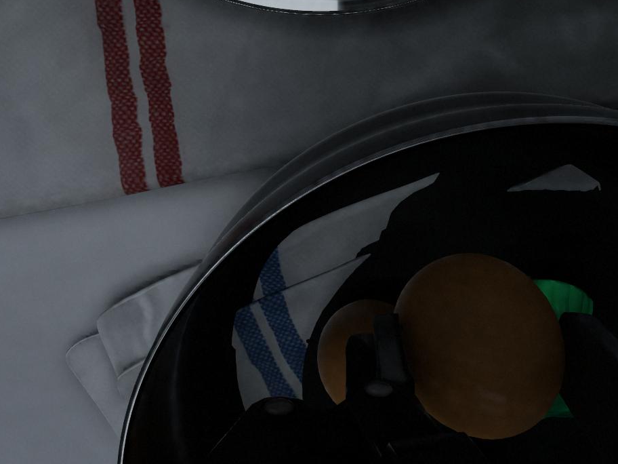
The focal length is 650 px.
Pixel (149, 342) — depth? Around 28.7 cm.
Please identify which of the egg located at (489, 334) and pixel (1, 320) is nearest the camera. The egg located at (489, 334).
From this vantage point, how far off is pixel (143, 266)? Around 28.8 cm.
